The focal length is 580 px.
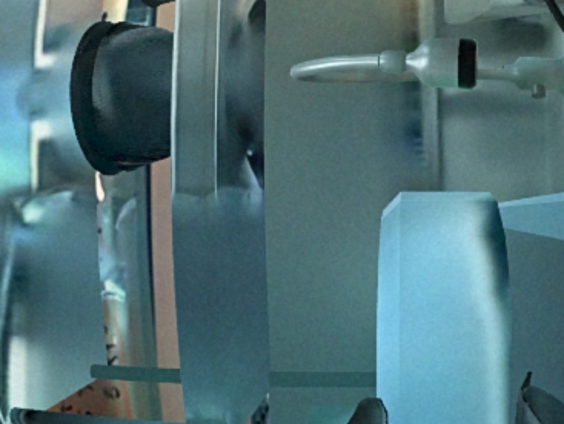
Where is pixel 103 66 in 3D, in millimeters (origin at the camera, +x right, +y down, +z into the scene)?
(-201, -160, 619)

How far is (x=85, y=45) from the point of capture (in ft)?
2.071

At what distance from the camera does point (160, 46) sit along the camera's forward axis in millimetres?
637

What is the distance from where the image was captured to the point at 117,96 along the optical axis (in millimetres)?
620

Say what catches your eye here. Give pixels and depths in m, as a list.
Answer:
- black pan (85,59): 0.624 m
- tap (434,57): 0.442 m

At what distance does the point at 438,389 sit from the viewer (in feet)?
0.304

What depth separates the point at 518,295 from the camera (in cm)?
42.7

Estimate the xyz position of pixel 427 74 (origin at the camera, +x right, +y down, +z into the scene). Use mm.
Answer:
(114, -112, 450)

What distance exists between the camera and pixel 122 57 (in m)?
0.622

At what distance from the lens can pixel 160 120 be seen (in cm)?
64.0

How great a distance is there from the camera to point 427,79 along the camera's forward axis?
17.86 inches
